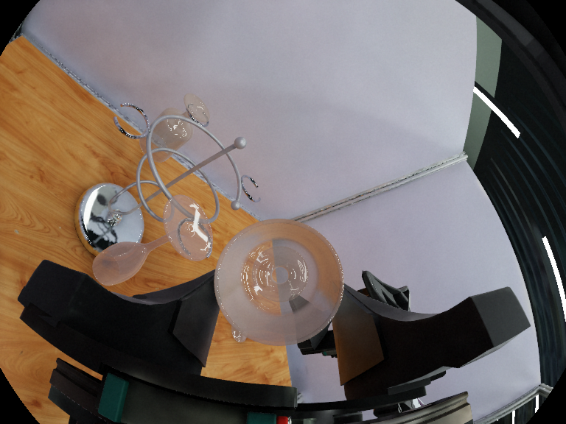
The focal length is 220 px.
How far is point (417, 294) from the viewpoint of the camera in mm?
639

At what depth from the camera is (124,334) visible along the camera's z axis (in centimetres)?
4.1

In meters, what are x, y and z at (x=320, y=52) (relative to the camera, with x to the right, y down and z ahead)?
(0.081, -0.346, 0.392)

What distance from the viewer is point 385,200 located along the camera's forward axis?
0.838 meters

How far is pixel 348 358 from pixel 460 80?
765mm

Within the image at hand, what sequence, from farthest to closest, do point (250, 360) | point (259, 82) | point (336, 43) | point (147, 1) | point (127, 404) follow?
point (250, 360) > point (259, 82) > point (336, 43) > point (147, 1) > point (127, 404)

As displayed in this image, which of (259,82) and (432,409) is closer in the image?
(432,409)

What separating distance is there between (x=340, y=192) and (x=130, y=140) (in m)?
0.744

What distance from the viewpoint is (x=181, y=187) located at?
0.550 metres

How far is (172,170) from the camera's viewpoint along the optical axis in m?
0.536

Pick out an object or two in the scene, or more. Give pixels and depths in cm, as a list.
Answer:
- silver wine glass rack [123,216]: 34.0 cm
- clear champagne flute [194,230]: 21.7 cm

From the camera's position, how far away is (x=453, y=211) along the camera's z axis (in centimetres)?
67.7

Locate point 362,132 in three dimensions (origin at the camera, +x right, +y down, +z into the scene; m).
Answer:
(0.240, -0.238, 0.611)

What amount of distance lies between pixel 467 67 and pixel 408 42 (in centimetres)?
24.3

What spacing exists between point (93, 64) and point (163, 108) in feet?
0.729

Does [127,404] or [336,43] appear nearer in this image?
[127,404]

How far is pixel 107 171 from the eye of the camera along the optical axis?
1.136 feet

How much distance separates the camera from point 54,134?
9.30 inches
